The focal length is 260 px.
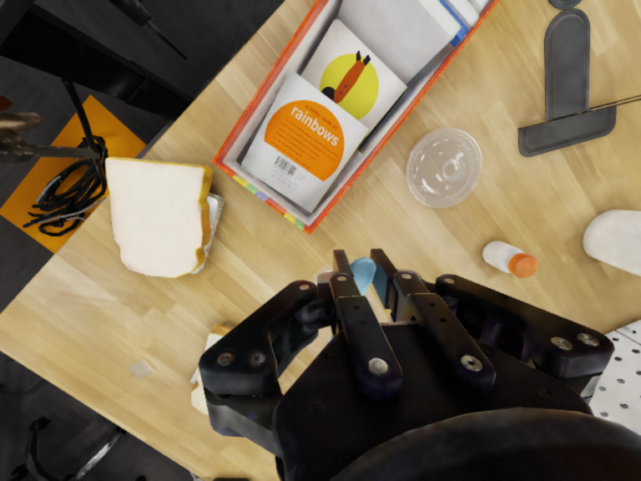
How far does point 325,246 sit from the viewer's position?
34.7cm

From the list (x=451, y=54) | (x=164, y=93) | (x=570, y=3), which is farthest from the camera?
(x=164, y=93)

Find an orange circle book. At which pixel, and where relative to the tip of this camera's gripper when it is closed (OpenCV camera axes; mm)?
(320,143), offset (-25, -109, 83)

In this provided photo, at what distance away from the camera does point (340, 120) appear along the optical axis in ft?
0.81

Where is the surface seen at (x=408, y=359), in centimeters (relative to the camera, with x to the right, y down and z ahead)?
(2.7, 3.7, 8.2)

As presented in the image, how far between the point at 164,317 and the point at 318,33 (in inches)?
15.25

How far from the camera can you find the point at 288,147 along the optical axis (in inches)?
10.15

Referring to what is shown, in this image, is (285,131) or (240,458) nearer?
(285,131)

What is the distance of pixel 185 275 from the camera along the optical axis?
35.0 cm

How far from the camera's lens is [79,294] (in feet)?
1.15

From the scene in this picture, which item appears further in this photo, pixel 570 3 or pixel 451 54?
pixel 570 3

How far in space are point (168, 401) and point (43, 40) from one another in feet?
1.82

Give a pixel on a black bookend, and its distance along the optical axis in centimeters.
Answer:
(582, 124), 31.7 centimeters

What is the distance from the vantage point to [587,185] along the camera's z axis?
340mm

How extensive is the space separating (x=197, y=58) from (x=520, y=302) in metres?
1.16

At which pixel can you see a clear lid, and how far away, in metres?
(431, 169), 0.307 metres

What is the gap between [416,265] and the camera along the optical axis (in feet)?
1.18

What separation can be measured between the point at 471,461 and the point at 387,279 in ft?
0.34

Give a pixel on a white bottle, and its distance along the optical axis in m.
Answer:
(497, 251), 0.333 m

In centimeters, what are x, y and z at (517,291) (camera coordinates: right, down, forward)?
(28.5, 7.4, 37.9)

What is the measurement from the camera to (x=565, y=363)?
79mm
